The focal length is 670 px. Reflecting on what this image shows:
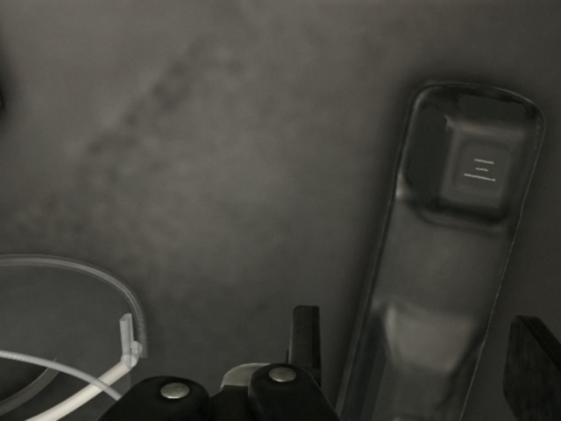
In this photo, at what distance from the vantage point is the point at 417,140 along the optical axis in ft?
0.73

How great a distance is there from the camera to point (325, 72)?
236 millimetres

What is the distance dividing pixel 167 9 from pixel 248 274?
4.08 inches

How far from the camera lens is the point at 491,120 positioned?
0.21 meters

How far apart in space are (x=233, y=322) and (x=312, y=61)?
0.356ft

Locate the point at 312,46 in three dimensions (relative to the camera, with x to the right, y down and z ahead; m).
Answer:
(0.011, -0.057, 0.233)

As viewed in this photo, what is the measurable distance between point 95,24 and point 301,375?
16.3cm

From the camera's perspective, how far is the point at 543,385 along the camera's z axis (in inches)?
5.47

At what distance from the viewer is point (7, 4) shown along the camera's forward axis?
0.23 meters

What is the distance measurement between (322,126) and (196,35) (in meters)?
0.06

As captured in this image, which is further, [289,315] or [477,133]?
[289,315]

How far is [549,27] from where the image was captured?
22.7 centimetres

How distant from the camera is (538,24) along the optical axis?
0.745 feet

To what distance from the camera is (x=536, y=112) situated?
0.706 feet

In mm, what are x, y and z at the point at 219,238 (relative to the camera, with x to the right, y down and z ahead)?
(-24, 11, 259)

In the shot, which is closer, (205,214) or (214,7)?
(214,7)

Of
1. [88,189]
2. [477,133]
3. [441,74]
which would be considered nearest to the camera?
[477,133]
